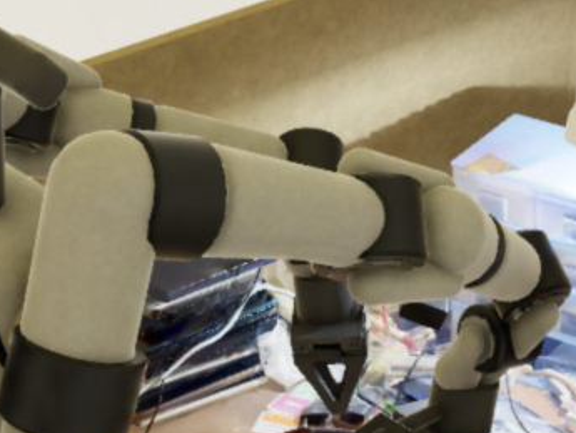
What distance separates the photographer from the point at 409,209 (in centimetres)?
234.4

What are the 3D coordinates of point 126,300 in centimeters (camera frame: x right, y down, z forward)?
(-11.0, 5.7, 217.4)

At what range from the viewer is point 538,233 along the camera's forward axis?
2.61 meters

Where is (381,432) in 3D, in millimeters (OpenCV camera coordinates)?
(77, 178, 2642)

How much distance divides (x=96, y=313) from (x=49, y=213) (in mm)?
75

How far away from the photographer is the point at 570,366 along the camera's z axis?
3049 millimetres

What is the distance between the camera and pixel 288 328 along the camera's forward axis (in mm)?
3100

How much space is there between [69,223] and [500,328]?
56.9 centimetres

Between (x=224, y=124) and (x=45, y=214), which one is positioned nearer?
(x=45, y=214)

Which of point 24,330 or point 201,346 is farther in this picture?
point 201,346

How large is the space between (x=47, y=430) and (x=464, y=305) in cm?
95.3

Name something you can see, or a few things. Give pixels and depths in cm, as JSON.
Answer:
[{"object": "drawer", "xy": [551, 221], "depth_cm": 297.5}]

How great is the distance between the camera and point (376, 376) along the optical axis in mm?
3016

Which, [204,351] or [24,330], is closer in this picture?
[24,330]

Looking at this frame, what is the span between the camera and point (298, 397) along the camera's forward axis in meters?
3.03

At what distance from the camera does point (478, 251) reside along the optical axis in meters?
2.40

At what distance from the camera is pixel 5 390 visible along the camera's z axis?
2.20 m

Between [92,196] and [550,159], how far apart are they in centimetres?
95.1
